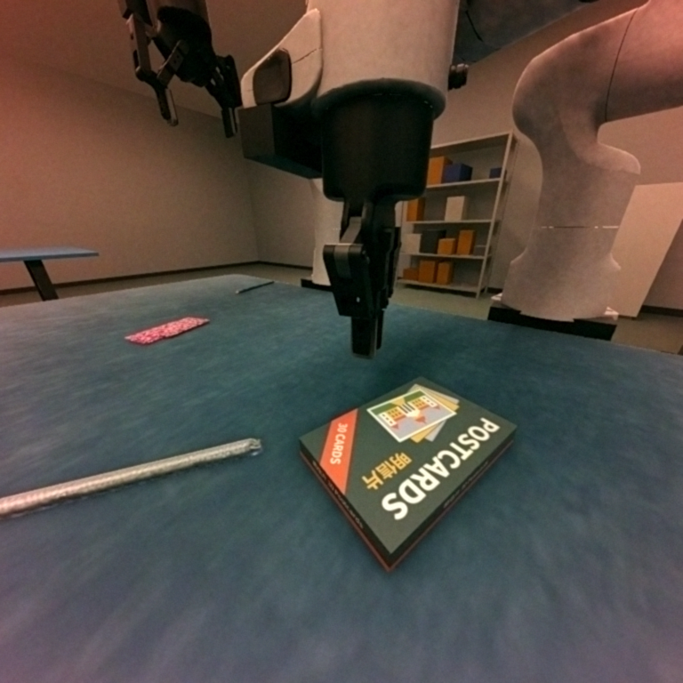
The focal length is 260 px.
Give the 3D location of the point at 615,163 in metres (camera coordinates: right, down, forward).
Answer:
(0.367, -0.239, 0.346)

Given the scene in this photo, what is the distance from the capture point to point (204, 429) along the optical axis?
0.743 ft

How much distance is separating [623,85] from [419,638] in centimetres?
58.9

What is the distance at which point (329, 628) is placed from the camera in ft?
0.373

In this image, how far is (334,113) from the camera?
15.3 centimetres

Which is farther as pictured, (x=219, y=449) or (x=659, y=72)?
(x=659, y=72)

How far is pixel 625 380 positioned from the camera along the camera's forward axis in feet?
0.961

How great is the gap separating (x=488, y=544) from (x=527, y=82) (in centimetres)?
58.6

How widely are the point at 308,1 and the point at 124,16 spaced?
1.490 ft

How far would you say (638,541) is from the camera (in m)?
0.144

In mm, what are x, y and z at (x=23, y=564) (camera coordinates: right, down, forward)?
(-168, 118, 137)

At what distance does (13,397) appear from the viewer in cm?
27.2

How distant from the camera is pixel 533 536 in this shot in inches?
5.77

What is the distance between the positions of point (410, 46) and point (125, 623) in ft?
0.996

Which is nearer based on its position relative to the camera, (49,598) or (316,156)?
(49,598)

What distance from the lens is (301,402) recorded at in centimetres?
26.1

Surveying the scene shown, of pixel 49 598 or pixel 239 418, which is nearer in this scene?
pixel 49 598

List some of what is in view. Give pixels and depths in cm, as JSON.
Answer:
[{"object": "dark box", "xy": [391, 470], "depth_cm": 16.8}, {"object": "long thin tube", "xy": [111, 481], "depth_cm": 17.4}]
